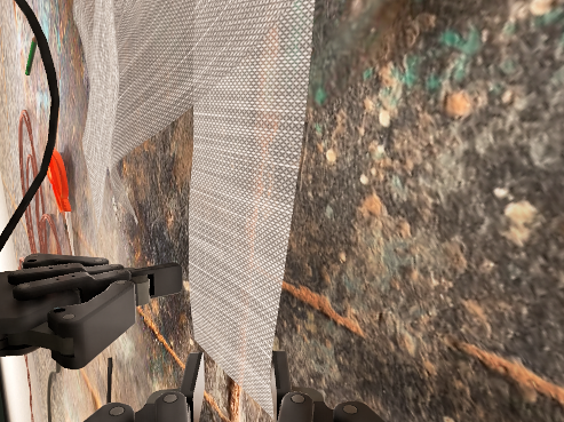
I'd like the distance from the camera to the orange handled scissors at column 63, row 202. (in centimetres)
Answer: 59.5 cm
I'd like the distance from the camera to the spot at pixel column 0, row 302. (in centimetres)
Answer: 22.0 cm
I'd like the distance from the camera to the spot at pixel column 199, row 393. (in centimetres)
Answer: 18.1 cm
